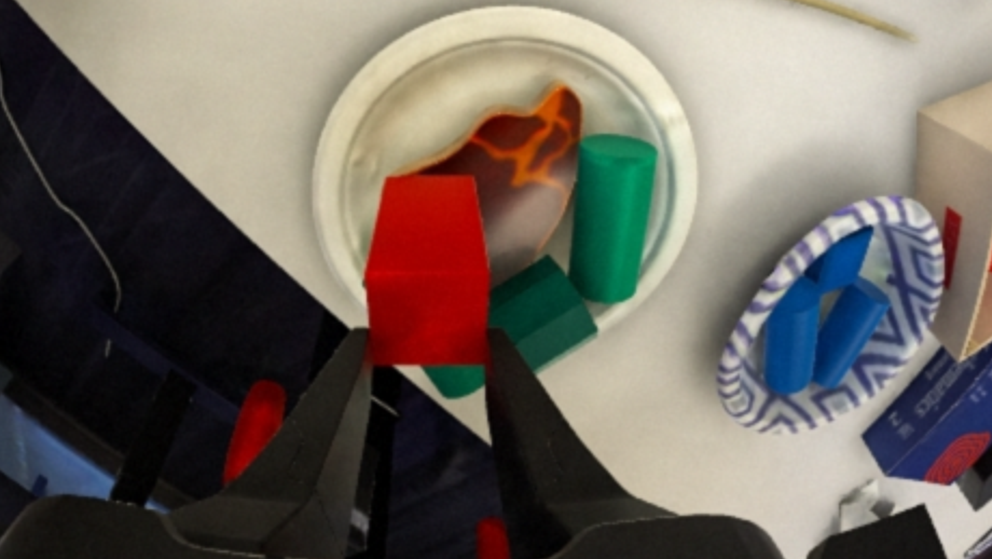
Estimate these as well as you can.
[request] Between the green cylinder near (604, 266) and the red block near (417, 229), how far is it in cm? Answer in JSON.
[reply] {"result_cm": 8.6}
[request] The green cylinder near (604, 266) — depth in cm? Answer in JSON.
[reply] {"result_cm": 18.9}
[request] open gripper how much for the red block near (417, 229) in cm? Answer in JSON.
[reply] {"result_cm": 2.9}
